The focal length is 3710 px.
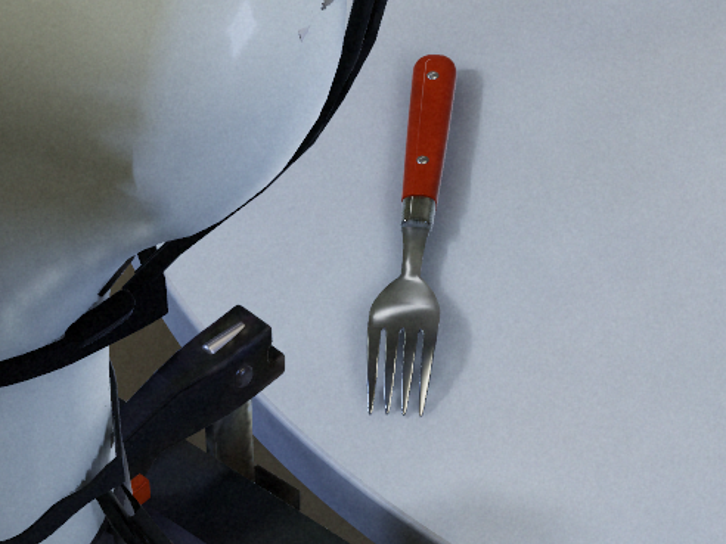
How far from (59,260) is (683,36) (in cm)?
68.4

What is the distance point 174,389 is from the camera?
124.0 cm

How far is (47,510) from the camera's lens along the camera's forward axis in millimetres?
960

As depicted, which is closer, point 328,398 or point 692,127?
point 328,398

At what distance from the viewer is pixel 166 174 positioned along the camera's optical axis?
2.668 feet

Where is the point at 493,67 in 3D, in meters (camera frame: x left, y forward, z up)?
(-0.052, 1.490, 0.082)

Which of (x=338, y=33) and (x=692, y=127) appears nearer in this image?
(x=338, y=33)

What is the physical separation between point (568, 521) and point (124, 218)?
508mm

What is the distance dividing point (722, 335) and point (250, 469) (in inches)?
7.52

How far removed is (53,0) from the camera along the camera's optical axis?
797 mm

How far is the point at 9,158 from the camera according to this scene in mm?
817

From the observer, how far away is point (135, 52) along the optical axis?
0.80 m

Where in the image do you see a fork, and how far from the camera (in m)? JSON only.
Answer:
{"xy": [425, 164], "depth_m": 1.430}

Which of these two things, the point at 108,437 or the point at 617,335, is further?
the point at 617,335

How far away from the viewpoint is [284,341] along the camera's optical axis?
4.524 ft

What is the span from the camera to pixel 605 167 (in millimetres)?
1444

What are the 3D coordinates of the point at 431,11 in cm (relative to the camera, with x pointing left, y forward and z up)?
(-2.8, 151.7, 10.7)

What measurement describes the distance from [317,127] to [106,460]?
5.93 inches
